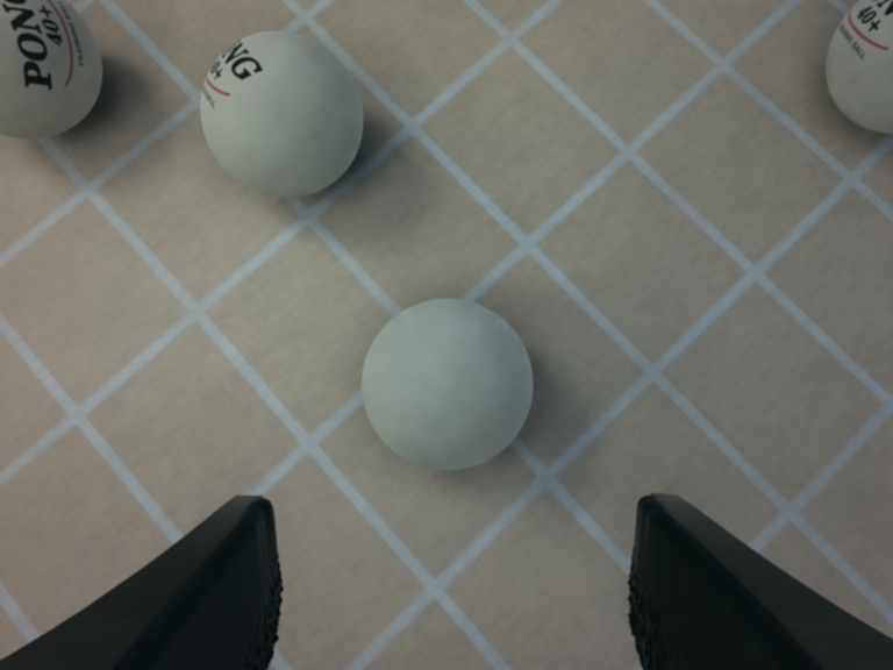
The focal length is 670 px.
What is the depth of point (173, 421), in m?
0.174
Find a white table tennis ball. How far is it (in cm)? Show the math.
Position in the image: (294, 140)
Edge pixels: (281, 31), (281, 196)
Span in pixels = 196 − 31 = 165 px
Physical span ≈ 3.8 cm
Depth = focal length × physical span ÷ span in pixels = 670 × 3.8 ÷ 165 = 15.4 cm
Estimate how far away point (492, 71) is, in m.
0.196
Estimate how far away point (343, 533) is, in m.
0.169
